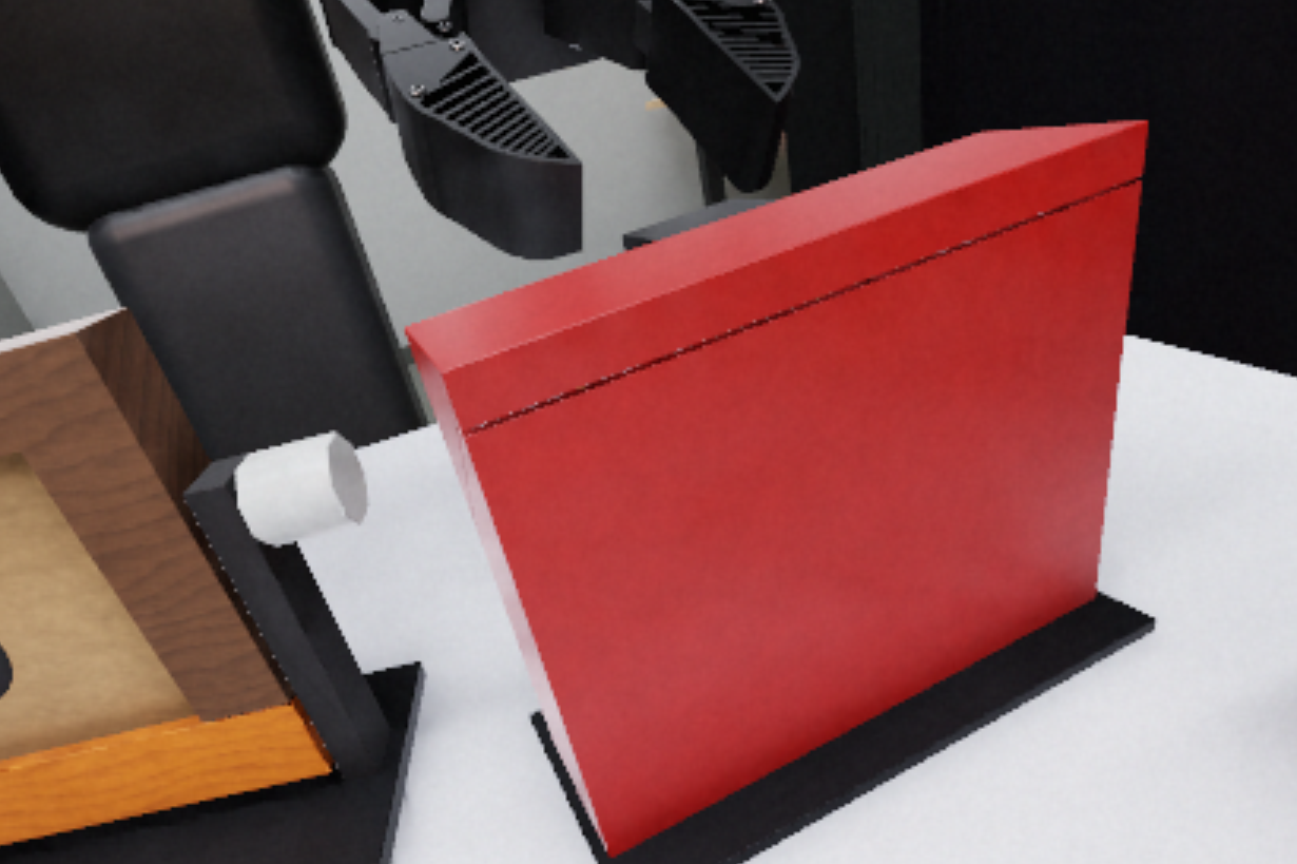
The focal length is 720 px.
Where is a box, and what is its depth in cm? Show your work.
Position in the image: (899, 498)
Edges: (767, 200), (944, 749)
Apparent size = sqrt((944 - 767)**2 + (749 - 200)**2) = 577 px
True size ~ 12.8 cm
Depth = focal length * true size / apparent size = 720 * 12.8 / 577 = 16.0 cm
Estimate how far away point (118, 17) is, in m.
0.44
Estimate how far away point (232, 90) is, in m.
0.47
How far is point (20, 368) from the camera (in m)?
0.14
